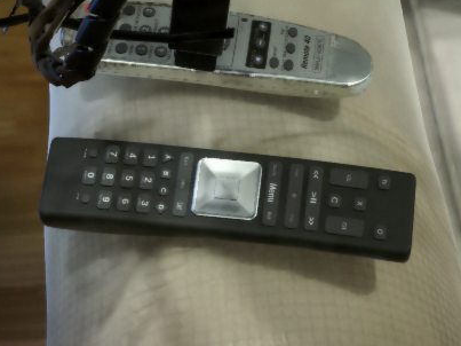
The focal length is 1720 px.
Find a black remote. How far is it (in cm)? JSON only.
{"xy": [335, 194], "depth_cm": 85.3}
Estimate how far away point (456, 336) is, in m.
0.91
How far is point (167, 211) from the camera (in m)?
0.86
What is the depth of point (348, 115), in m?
0.94
